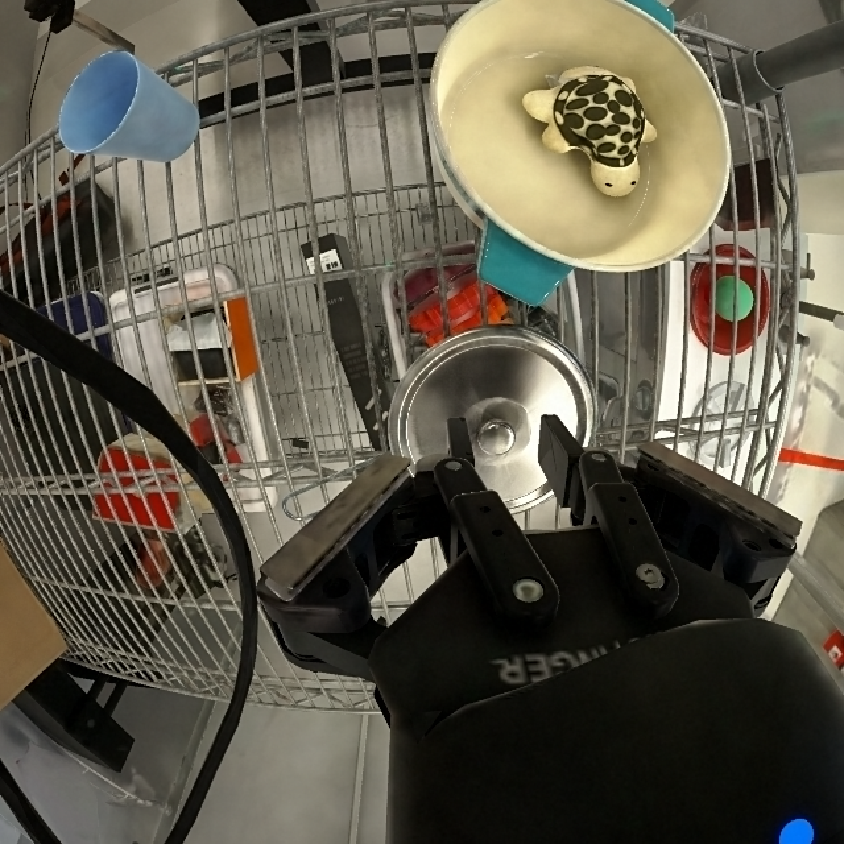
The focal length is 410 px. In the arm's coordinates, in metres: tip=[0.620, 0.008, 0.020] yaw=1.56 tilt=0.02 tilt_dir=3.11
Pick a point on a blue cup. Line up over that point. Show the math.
Blue cup: at (148, 128)
Where the gripper would land: (497, 429)
Offset right in the picture ≈ -0.146 m
Offset up in the picture ≈ 0.149 m
Picture right, in the arm's axes = (cos(yaw), sin(yaw)) = (cos(1.56), sin(1.56)) = (0.011, 1.000)
Picture up, in the arm's axes = (-sin(yaw), cos(yaw)) = (-1.000, 0.011)
Move = offset right × picture right + offset up × picture up = -0.146 × (0.011, 1.000) + 0.149 × (-1.000, 0.011) = (-0.151, -0.144) m
Goal = tip + move = (0.620, 0.008) + (-0.151, -0.144) = (0.469, -0.136) m
Length of the move = √((-0.151)² + (-0.144)²) = 0.209 m
Already lined up (within 0.02 m)? 0.209 ≥ 0.02, so no
